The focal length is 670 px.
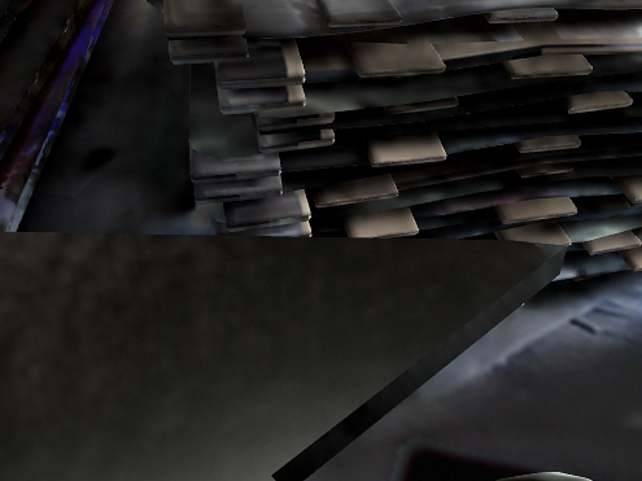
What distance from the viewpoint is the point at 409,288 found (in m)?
0.160

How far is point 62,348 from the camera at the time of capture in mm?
151

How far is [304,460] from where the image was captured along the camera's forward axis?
130 mm

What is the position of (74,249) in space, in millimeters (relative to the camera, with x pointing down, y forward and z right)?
(2, 177, -63)

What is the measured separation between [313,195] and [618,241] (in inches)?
6.08

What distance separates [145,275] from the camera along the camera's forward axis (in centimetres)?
16.8

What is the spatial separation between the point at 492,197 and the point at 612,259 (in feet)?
0.302

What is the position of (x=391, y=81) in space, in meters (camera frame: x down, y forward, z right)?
(-0.058, 0.244, 0.026)

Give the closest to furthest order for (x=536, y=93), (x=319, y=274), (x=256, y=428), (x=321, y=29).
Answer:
(x=256, y=428), (x=319, y=274), (x=321, y=29), (x=536, y=93)

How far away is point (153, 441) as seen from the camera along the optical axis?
13.1 centimetres

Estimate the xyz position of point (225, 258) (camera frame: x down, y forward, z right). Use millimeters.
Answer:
(5, 172, -24)

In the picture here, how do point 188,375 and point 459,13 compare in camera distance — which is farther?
point 459,13

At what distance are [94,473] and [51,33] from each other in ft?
1.346

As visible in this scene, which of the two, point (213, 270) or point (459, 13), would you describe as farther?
point (459, 13)

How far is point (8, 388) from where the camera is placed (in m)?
0.144

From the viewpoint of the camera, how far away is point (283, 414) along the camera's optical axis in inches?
5.29

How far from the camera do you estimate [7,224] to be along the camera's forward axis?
39.9 cm

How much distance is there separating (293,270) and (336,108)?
0.084 metres

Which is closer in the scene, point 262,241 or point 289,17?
point 262,241

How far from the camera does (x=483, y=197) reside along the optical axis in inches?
11.36

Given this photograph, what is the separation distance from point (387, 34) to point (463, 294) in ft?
0.414

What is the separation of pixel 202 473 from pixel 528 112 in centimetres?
19.5

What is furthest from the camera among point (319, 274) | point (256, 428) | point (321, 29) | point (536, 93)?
point (536, 93)
